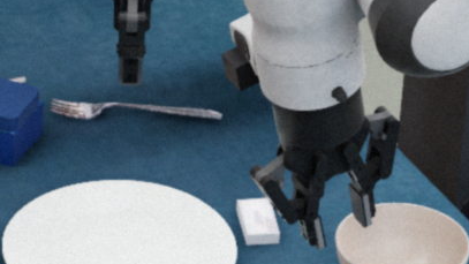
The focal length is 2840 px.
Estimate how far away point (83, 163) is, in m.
2.663
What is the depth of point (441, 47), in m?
2.190
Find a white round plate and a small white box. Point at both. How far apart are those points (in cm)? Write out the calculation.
White round plate: pixel (89, 229), depth ≈ 256.8 cm
Small white box: pixel (259, 217), depth ≈ 259.3 cm
Offset in the image plane ≈ 15.4 cm
Depth offset = 259.3 − 256.8 = 2.5 cm
Total distance = √(offset in the image plane² + depth offset²) = √(15.4² + 2.5²) = 15.6 cm
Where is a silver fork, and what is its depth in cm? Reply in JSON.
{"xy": [76, 113], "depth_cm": 272.8}
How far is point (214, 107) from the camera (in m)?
2.760
